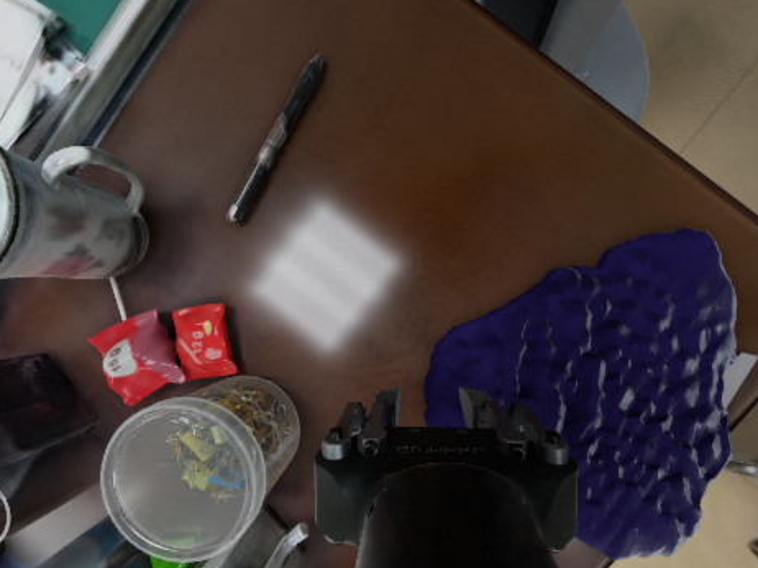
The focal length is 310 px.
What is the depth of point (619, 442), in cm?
24.0
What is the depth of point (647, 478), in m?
0.240
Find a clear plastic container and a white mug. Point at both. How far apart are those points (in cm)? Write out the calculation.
Clear plastic container: pixel (155, 468), depth ≈ 18.6 cm
White mug: pixel (91, 232), depth ≈ 20.3 cm
Gap in the image plane ≈ 15.6 cm
Depth gap = 20.3 − 18.6 = 1.7 cm
Distance = √(gap in the image plane² + depth gap²) = √(15.6² + 1.7²) = 15.7 cm
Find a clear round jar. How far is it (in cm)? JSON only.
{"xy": [246, 404], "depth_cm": 21.0}
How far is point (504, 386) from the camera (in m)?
0.243
